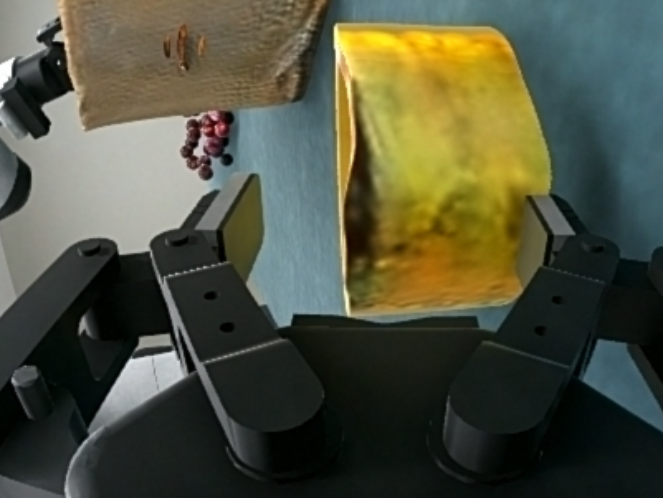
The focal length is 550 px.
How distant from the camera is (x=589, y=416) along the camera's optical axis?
0.220 ft

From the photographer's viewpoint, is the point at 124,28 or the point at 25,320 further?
the point at 124,28

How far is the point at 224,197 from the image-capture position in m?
0.13

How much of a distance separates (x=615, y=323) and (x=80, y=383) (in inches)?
4.19

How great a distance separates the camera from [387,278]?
14.2 cm

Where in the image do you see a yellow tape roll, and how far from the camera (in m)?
(424, 191), 0.130 m

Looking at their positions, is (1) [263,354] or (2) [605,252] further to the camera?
(2) [605,252]

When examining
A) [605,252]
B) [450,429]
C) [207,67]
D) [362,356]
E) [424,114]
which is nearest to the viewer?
[450,429]

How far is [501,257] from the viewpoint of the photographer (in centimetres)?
13.9

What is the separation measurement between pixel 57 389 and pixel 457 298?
0.351ft

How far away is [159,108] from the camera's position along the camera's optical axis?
0.35 metres

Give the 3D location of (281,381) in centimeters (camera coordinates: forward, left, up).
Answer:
(6.6, 0.6, -1.6)

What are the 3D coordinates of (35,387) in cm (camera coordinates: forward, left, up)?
(7.5, 4.5, -2.2)

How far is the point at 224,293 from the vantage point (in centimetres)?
8.7

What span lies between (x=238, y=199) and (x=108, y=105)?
24.2cm

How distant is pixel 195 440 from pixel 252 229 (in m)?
0.08

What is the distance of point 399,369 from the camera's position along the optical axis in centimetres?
7.9

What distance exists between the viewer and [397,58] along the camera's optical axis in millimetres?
132
